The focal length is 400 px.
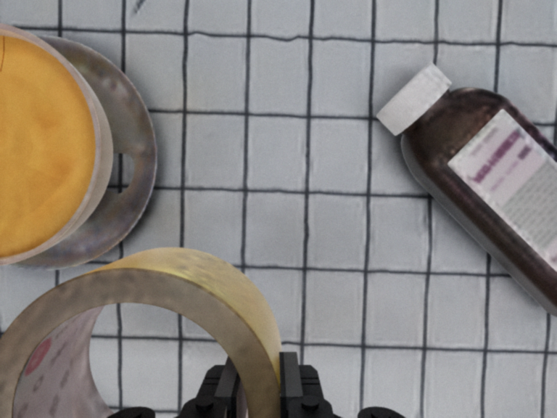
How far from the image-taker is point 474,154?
0.210m

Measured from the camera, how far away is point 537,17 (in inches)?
9.59

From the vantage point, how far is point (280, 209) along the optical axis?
249 millimetres

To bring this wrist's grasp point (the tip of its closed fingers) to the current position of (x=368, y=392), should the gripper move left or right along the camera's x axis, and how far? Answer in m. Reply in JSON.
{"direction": "right", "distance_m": 0.062}

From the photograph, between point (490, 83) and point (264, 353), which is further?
point (490, 83)

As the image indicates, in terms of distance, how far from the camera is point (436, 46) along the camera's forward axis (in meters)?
0.246

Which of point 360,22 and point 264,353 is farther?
point 360,22

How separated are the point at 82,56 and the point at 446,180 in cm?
22.2

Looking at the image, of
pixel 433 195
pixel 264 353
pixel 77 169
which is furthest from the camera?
pixel 433 195

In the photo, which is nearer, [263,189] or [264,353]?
[264,353]

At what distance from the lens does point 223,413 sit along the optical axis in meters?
0.107

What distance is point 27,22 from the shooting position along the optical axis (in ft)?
0.805

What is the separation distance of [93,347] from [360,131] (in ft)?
0.709

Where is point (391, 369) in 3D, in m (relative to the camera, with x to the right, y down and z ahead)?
(0.071, 0.101, 0.252)

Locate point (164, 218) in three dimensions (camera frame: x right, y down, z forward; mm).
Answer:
(-71, 6, 250)

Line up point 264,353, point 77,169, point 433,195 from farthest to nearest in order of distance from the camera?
point 433,195 > point 77,169 > point 264,353

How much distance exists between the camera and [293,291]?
0.821ft

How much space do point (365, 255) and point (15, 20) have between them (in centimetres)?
25.9

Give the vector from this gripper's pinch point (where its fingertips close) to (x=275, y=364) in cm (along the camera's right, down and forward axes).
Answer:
(0.5, -1.4, -1.7)

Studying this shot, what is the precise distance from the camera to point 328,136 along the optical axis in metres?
0.248

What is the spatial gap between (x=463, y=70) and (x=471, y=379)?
19.4cm

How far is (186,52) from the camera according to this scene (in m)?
0.247

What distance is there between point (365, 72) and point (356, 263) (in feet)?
0.388

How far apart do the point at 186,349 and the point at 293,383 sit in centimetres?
14.6

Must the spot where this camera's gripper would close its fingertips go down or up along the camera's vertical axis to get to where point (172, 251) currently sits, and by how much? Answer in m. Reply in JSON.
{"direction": "up", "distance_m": 0.048}

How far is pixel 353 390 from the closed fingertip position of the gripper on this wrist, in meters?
0.128

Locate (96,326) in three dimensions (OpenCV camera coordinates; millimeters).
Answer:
(-115, 74, 252)
